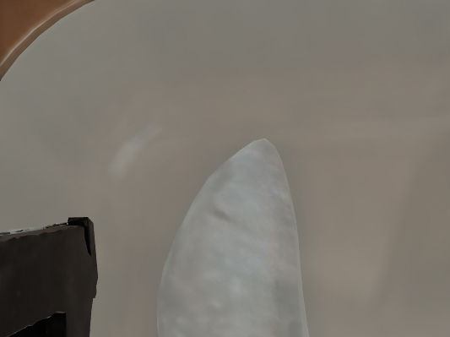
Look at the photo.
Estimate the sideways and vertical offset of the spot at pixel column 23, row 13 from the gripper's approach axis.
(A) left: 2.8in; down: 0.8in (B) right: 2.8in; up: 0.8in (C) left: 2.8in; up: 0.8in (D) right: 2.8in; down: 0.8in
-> C
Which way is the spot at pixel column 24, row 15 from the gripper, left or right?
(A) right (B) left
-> B
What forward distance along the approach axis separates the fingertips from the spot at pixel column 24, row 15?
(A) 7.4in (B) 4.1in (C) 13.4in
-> B
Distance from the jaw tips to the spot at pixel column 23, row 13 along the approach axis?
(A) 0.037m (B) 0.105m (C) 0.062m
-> B
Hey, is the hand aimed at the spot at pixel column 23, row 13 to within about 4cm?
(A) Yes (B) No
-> B
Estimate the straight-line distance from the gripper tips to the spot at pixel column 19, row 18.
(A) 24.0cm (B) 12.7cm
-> B
